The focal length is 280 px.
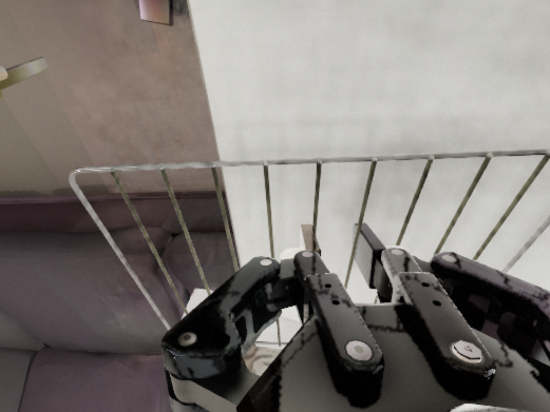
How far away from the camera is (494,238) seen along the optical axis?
0.199 metres

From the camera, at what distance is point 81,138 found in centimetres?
98.2

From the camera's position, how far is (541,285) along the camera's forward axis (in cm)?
22.9

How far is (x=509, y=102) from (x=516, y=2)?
42mm

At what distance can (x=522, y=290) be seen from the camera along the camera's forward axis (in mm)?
95

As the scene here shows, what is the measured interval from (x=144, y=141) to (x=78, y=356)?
949mm

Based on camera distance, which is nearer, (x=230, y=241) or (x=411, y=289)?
(x=411, y=289)

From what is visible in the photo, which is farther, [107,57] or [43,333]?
[43,333]

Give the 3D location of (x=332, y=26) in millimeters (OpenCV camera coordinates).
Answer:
(24, -76, 124)

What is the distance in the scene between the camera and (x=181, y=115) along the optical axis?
0.920 meters

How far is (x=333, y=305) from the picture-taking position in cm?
8.3

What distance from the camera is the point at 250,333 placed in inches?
4.12

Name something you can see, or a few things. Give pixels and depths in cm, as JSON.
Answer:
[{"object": "oven wire rack", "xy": [537, 169], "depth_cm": 12.8}]

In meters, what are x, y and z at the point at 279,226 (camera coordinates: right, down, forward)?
(0.002, 0.015, 0.198)

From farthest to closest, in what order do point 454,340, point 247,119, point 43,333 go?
point 43,333 > point 247,119 > point 454,340

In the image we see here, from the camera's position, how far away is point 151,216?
96.3cm

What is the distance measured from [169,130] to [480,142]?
3.129 ft
